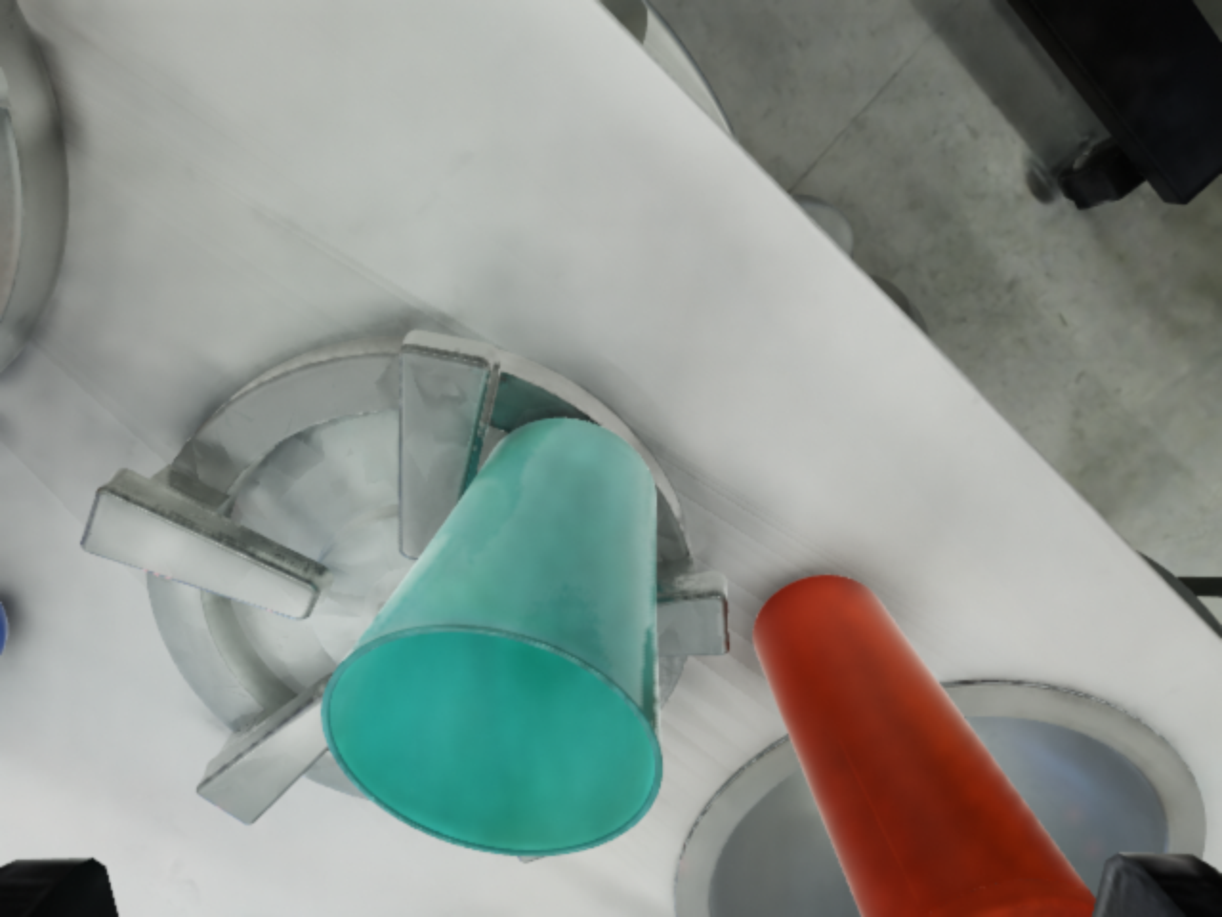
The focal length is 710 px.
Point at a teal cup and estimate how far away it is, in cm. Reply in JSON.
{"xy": [497, 625], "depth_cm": 8.8}
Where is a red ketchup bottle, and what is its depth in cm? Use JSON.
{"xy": [860, 746], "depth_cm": 13.3}
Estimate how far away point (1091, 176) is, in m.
0.515
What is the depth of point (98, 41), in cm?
13.2
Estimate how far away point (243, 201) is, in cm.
14.4
